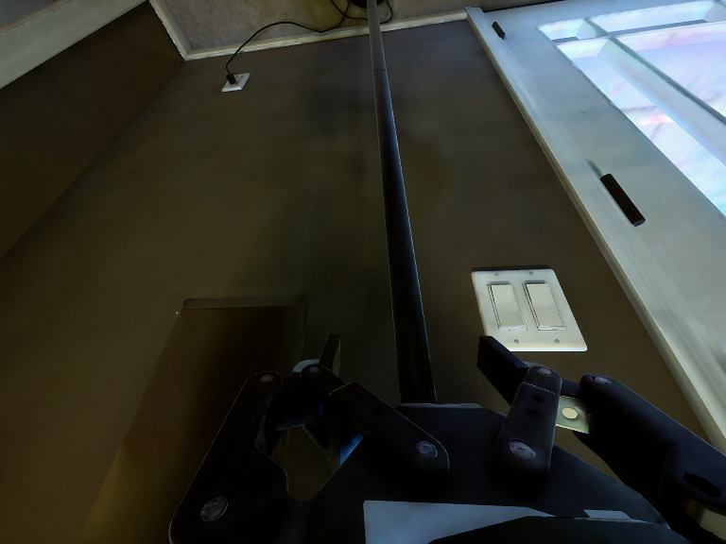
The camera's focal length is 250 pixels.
Question: How much is the distance from the point at [49, 9] to the black floor lamp located at [408, 300]?
Options: 170.8 centimetres | 112.4 centimetres
Answer: 112.4 centimetres

Question: Checking: how far is the point at [493, 108] from the point at [337, 346]?
Options: 69.3 centimetres | 143.6 centimetres | 297.6 centimetres
Answer: 69.3 centimetres

Question: How much further from the camera does the point at [493, 108] appear to be than the black floor lamp located at [408, 300]?
Options: 137.8 centimetres | 75.7 centimetres | 41.6 centimetres
Answer: 41.6 centimetres

Question: The point at [658, 4] to the point at [282, 70], how far?
Options: 231.8 centimetres | 451.1 centimetres | 119.1 centimetres | 61.2 centimetres
Answer: 119.1 centimetres

Question: depth of the point at [129, 76]
Options: 367.2 centimetres | 78.4 centimetres | 169.7 centimetres
Answer: 78.4 centimetres

Question: Which is the closer of the two, the point at [337, 346] or the point at [282, 70]?
Options: the point at [282, 70] | the point at [337, 346]
Answer: the point at [337, 346]

